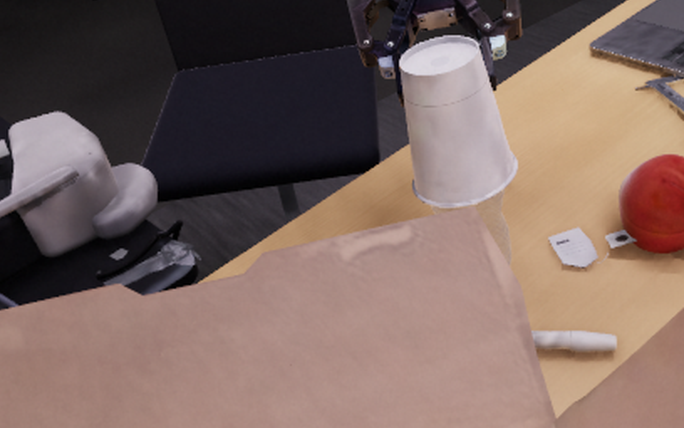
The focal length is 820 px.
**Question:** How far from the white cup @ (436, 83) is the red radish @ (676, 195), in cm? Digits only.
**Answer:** 23.8

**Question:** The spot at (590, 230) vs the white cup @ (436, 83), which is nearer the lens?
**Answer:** white cup @ (436, 83)

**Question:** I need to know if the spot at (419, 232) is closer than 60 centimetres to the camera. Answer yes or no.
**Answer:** Yes

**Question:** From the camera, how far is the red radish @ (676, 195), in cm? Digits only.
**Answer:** 66.1

